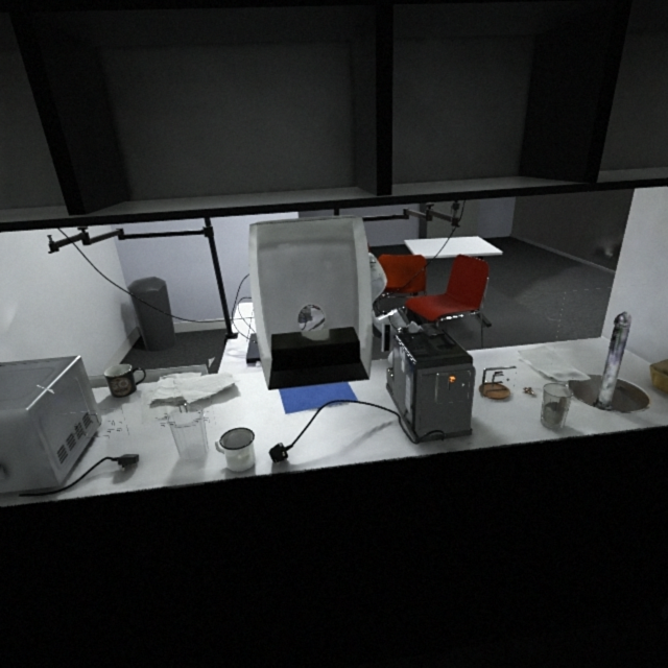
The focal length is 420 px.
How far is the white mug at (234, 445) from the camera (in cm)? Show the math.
Real size ≈ 11.4 cm
Edges: (234, 427), (236, 470)
Size in pixels = sqrt((236 - 234)^2 + (470 - 427)^2) = 43 px
Distance from the camera = focal length * real size / size in pixels = 420 * 11.4 / 43 = 111.3 cm
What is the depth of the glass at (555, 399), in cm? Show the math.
Real size ≈ 13.3 cm
Edges: (547, 427), (560, 384)
Size in pixels = sqrt((560 - 547)^2 + (427 - 384)^2) = 45 px
Distance from the camera = focal length * real size / size in pixels = 420 * 13.3 / 45 = 124.1 cm
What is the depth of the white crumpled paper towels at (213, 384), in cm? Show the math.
Real size ≈ 18.9 cm
Edges: (181, 394), (233, 378)
Size in pixels = sqrt((233 - 181)^2 + (394 - 378)^2) = 54 px
Distance from the camera = focal length * real size / size in pixels = 420 * 18.9 / 54 = 147.0 cm
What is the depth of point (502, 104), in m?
1.07
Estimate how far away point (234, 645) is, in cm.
135.8
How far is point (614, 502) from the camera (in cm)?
130.6
